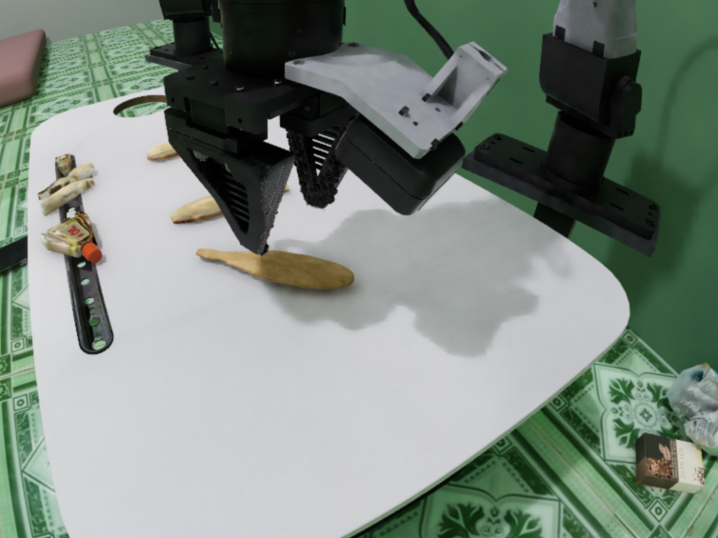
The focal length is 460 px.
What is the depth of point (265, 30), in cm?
17.4
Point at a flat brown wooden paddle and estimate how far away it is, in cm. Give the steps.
Location: (283, 267)
Edge pixels: (196, 253), (354, 279)
Size in the image = sqrt((354 - 196)^2 + (279 - 253)^2) = 160 px
Actual size: about 10.9 cm
Distance from the camera = focal length * actual size / size in the image = 460 * 10.9 / 160 = 31.3 cm
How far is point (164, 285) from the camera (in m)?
0.29
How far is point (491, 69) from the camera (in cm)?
16.2
